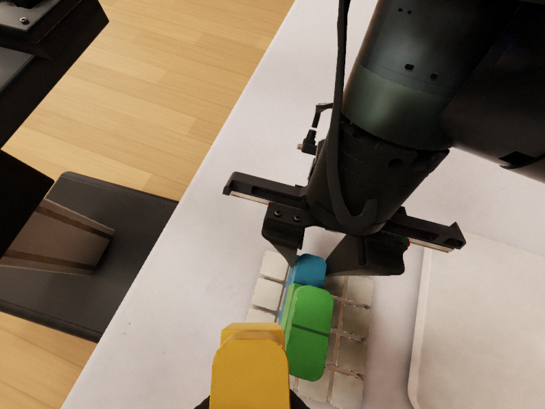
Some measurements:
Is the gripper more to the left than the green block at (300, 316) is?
Yes.

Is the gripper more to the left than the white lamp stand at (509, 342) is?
Yes.

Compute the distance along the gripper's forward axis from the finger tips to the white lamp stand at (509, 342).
12.3 cm.

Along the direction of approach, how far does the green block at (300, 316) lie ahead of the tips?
5.3 cm.

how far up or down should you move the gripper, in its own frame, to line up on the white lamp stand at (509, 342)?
5.0 cm down.

